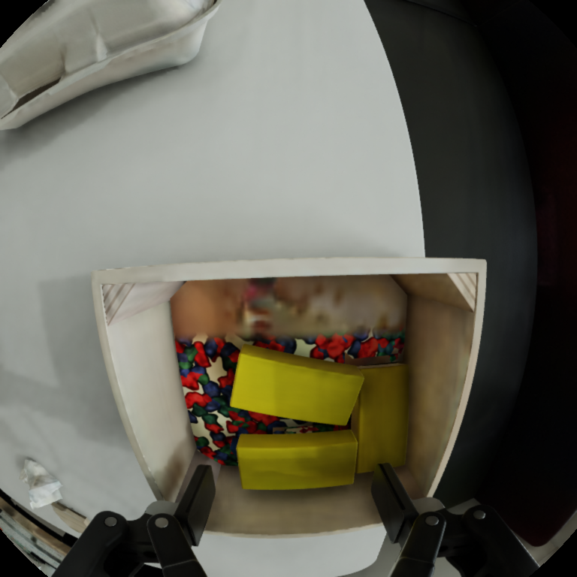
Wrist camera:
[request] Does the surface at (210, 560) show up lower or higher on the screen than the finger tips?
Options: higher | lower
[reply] lower
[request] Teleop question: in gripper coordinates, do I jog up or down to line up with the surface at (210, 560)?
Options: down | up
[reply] down
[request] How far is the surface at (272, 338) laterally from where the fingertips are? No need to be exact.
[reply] Left: 1 cm
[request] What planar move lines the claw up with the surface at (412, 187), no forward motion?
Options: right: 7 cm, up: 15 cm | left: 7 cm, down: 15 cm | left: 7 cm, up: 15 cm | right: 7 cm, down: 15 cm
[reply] right: 7 cm, up: 15 cm
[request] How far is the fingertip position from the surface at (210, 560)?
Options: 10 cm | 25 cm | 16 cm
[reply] 25 cm
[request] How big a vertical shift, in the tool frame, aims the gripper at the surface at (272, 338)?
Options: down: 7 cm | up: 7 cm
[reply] up: 7 cm
